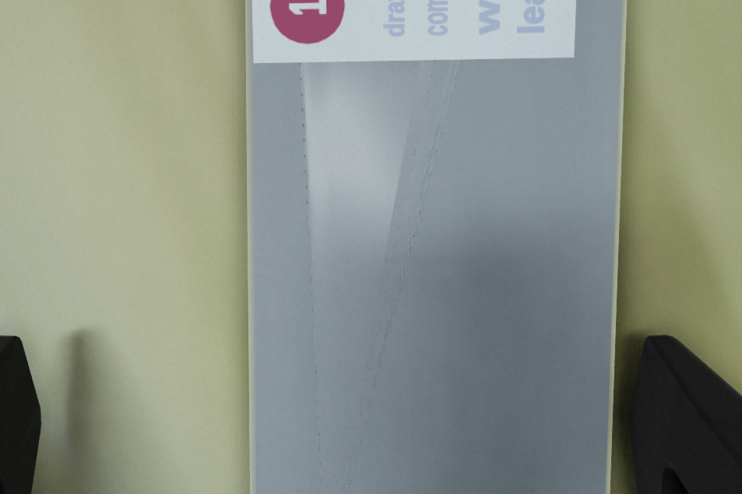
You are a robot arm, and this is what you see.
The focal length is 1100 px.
Q: What about the spot at x=319, y=8, within 88 millimeters of the jaw tips? (yes/no)
A: Yes
Q: Is the arm lined up on the grey pencil case seen at x=472, y=275, give or take 37 millimeters? (yes/no)
A: Yes
Q: Quick sanity check: is the spot at x=125, y=351 closer than 70 millimeters to the end effector tips? (yes/no)
A: Yes
Q: Please report the left/right offset of the spot at x=221, y=266 from the gripper. (in millimetres)
A: 15 to the left
Q: What is the remaining forward travel for the fingers to reach the grey pencil case seen at x=472, y=275? (in millimetres)
A: 6
Q: Let me know the depth of the spot at x=221, y=266. (in millimetres)
A: 144
